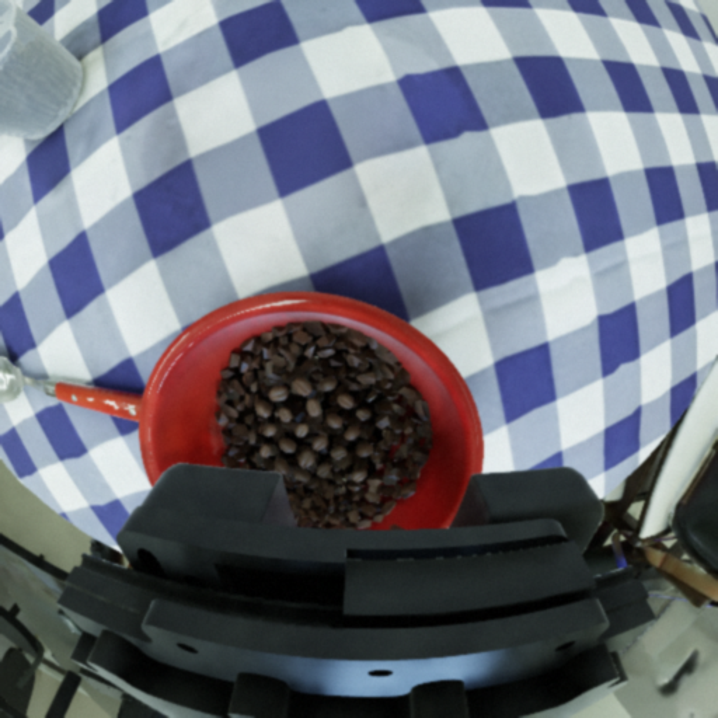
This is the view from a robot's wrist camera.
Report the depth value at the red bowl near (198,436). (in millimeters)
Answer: Close to 180 mm.
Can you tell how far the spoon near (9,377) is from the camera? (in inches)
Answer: I'd estimate 7.1 in.
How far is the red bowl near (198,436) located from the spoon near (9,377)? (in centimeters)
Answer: Just about 18.8 cm.
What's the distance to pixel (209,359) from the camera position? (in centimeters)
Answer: 16.2 cm or so.
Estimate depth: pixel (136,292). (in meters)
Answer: Its depth is about 0.176 m.
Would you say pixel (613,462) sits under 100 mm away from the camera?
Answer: no
